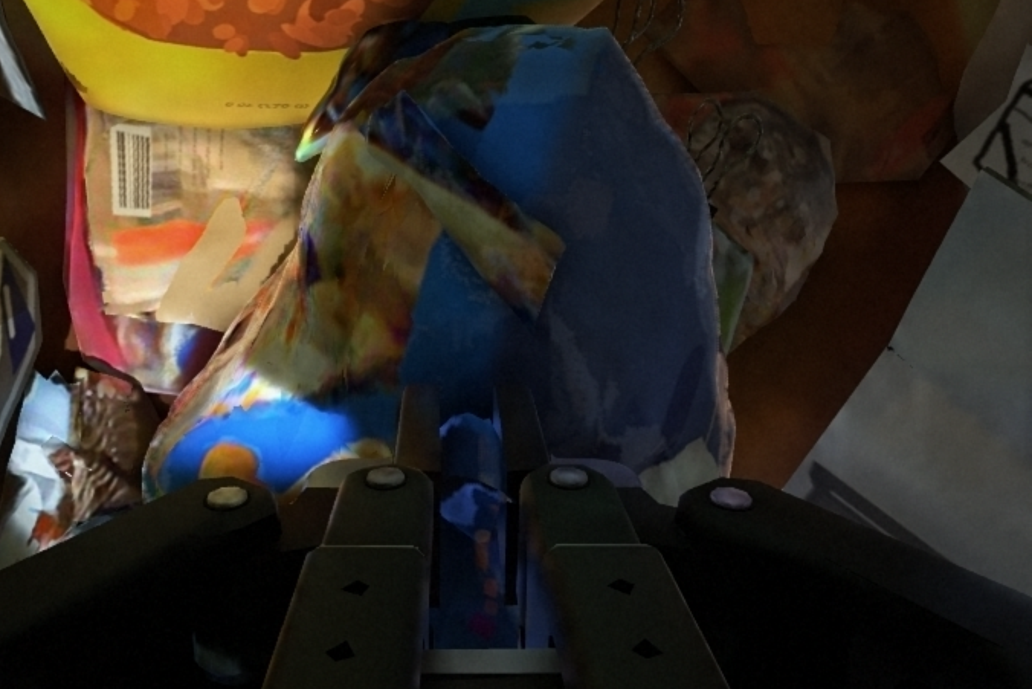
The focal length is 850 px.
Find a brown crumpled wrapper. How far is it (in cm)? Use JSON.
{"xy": [129, 411], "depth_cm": 26.7}
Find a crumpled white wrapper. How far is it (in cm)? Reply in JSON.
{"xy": [25, 524], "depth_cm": 24.6}
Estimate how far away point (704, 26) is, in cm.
33.0
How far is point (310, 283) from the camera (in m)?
0.17
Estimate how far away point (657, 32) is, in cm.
32.6
